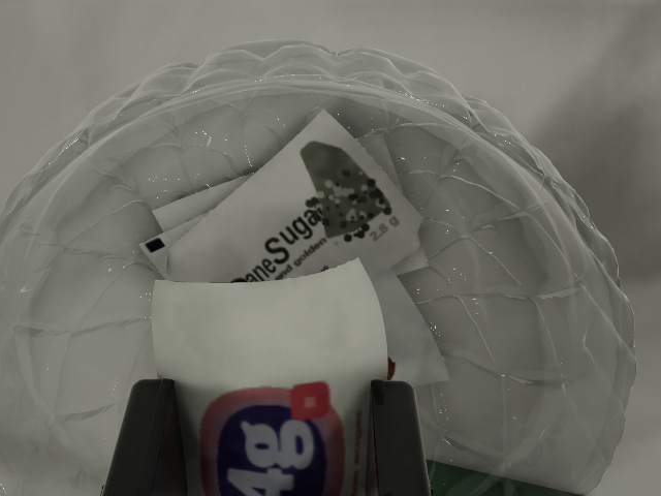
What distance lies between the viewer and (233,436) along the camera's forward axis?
13.5 centimetres

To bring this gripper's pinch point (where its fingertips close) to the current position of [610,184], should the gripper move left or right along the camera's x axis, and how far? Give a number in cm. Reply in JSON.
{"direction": "right", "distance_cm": 7.2}

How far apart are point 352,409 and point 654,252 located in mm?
115

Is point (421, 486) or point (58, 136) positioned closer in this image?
point (421, 486)

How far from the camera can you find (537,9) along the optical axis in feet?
0.636

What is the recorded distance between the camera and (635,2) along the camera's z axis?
194 millimetres

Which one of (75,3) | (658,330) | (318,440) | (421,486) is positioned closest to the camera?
(421,486)

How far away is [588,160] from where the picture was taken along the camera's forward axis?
8.26 inches

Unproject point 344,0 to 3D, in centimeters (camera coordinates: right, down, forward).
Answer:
(0.3, -5.1, 19.2)

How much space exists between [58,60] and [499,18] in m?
0.093

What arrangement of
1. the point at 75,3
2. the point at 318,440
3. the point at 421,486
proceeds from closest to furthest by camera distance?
the point at 421,486 < the point at 318,440 < the point at 75,3

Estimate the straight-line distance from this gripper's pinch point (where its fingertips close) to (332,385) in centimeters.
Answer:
1.5

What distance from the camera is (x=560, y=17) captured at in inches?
7.67

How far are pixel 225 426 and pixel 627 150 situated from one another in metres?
0.119

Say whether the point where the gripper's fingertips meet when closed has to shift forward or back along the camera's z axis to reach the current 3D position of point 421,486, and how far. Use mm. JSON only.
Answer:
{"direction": "back", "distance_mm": 27}

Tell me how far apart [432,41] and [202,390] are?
3.85 inches

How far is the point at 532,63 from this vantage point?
0.654ft

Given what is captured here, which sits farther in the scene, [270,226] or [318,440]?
[270,226]

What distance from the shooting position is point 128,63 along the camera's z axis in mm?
198

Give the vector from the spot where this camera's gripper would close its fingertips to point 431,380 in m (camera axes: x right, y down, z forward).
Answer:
(0.032, 0.004, 0.077)

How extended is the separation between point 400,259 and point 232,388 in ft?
0.262

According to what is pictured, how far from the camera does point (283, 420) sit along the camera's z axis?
13.3cm

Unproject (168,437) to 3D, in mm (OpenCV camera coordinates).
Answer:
(-22, 26, 128)

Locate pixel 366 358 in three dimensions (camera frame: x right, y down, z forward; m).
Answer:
(0.005, 0.016, 0.133)

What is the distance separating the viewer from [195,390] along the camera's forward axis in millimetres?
134
